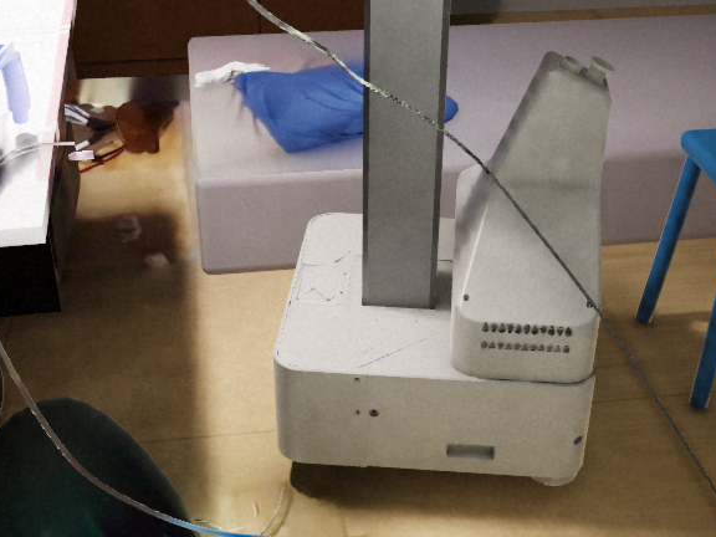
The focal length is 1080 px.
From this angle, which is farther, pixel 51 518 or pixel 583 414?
pixel 583 414

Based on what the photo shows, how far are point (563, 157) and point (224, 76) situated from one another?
3.908ft

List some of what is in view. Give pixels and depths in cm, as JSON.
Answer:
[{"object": "crumpled white tissue", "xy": [225, 72], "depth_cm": 261.3}, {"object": "blue cloth", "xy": [303, 105], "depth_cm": 248.7}, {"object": "cable", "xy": [41, 418], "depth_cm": 113.0}]

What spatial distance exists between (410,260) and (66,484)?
2.059 ft

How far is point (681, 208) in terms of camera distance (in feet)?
6.674

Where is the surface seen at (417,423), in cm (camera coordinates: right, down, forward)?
(9.2, 24.1, 168.5)

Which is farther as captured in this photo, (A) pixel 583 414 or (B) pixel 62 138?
(B) pixel 62 138

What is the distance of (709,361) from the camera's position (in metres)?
1.917

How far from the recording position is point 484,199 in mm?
1686

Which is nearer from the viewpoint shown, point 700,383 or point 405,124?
point 405,124

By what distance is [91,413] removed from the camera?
1693mm

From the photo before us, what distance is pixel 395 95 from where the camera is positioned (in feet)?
5.264

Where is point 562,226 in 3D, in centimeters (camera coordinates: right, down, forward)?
(31.1, -6.3, 164.3)

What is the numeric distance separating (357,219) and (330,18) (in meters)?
1.403

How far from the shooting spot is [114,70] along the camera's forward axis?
129.67 inches

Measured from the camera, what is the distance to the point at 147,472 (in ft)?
5.422

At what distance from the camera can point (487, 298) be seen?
5.245 feet

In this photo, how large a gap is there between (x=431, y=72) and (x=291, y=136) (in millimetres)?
833
